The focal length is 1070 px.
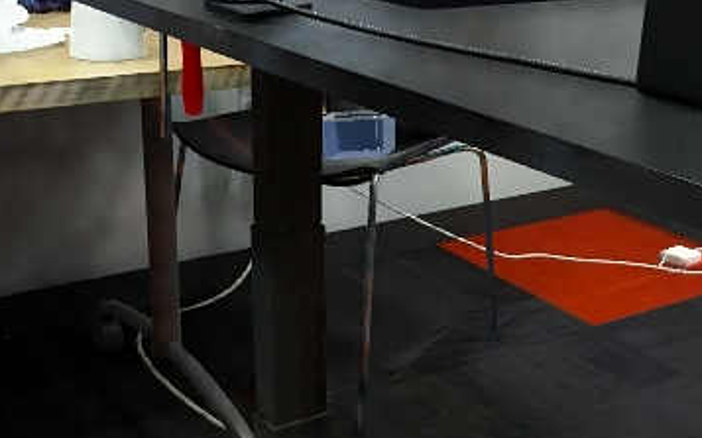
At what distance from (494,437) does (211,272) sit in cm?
87.7

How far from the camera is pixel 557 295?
2541mm

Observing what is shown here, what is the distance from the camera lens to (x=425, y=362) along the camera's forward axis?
2200mm

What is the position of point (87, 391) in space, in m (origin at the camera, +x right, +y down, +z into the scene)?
(-0.508, 0.335, 2.063)

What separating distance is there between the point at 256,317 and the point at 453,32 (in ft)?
2.16

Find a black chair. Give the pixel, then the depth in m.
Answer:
(413, 152), 1.959 m

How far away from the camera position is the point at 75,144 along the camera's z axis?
2.25 metres

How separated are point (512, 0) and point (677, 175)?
42.9 centimetres

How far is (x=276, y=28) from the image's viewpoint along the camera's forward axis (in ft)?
2.11

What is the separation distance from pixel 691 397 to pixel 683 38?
174.7 cm

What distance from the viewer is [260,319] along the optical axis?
1.23m

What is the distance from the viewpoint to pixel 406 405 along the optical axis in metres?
2.03

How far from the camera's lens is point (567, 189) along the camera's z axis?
306.6cm

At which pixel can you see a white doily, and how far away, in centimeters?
(26, 40), 144.6 centimeters

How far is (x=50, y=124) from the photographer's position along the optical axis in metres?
2.21

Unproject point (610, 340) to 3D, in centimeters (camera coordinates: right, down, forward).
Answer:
(56.6, 26.6, 231.0)
